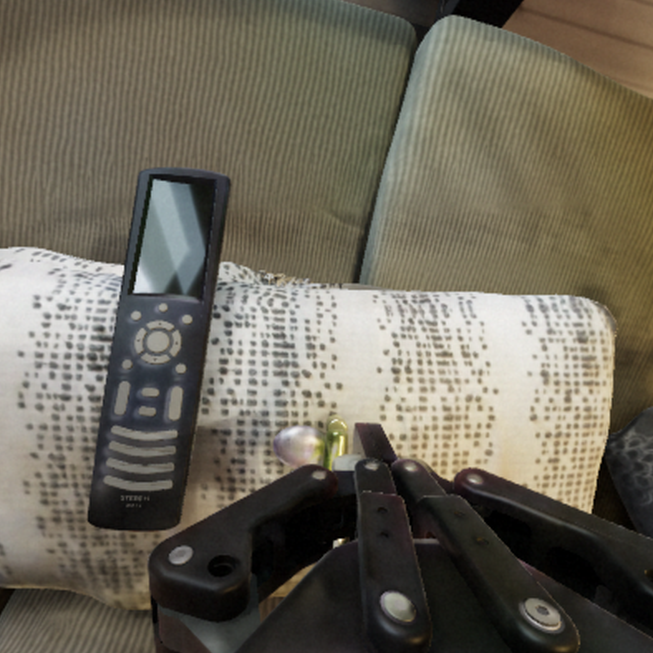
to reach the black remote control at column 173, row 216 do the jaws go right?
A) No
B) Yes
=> A)
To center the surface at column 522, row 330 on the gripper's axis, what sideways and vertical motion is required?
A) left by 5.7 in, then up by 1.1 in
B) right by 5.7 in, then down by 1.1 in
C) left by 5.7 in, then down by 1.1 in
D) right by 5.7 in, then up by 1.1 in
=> D)
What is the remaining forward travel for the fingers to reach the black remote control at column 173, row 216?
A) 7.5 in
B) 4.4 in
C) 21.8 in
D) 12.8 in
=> B)
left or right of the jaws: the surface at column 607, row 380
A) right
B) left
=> A)
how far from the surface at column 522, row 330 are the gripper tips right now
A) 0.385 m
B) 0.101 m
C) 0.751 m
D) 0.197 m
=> D)
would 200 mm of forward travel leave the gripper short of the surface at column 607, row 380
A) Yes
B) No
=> B)
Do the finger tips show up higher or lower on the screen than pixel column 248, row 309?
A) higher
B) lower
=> B)
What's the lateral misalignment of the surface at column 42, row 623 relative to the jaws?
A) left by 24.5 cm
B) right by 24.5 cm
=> A)
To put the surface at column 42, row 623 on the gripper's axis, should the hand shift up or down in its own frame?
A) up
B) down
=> B)
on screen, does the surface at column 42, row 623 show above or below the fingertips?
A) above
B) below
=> B)
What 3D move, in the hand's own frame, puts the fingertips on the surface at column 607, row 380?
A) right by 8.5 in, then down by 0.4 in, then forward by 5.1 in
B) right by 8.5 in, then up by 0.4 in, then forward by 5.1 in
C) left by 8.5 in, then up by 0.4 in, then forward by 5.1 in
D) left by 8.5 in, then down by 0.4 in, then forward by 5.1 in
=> A)
